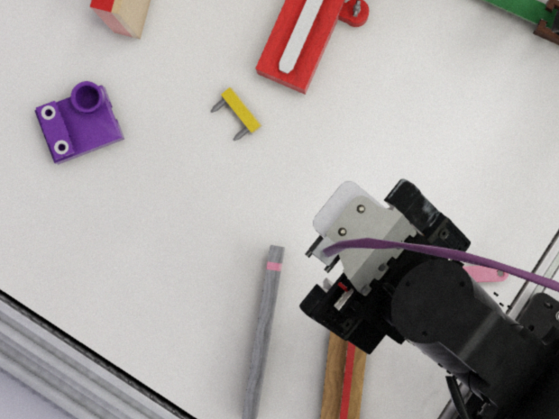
Give the 3D distance separating the grey plank at (255, 379) and the spot at pixel (202, 296). I need it in mm.
114 mm.

Guess how far the staple at (241, 112) is from the lens. I need it in mm.
1056 mm.

is the grey plank at (255, 379) further away than 590 mm from cam
Yes.

Let me know the depth of the spot at pixel (174, 287). I need it in mm.
1063 mm.

Estimate, in the real 3D scene, the distance from the staple at (241, 112) to the purple block at (68, 117). I need it in mm.
186 mm.

Tell me how far into the scene the purple block at (68, 117) sits, measured from the camera. I need it in mm.
1060 mm.

